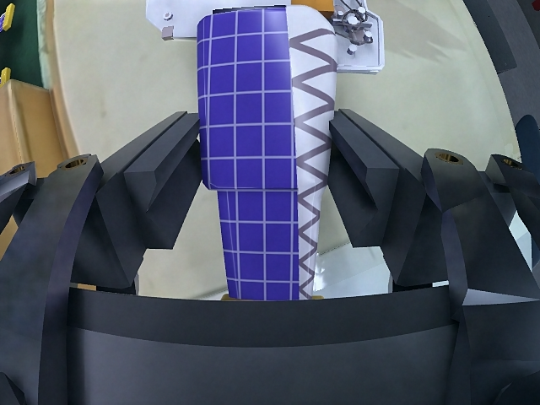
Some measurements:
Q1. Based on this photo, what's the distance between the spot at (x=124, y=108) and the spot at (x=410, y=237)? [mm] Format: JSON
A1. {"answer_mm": 230}

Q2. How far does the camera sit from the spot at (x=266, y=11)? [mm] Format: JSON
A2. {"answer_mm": 83}

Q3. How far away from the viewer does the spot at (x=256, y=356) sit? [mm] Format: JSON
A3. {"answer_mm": 20}

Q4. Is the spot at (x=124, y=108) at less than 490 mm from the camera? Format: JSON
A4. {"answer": true}

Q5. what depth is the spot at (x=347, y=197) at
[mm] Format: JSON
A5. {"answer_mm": 75}

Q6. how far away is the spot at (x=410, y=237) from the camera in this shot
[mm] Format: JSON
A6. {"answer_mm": 50}

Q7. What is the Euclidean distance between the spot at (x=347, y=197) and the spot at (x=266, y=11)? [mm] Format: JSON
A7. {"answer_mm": 70}

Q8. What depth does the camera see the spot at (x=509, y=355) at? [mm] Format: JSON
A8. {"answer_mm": 13}

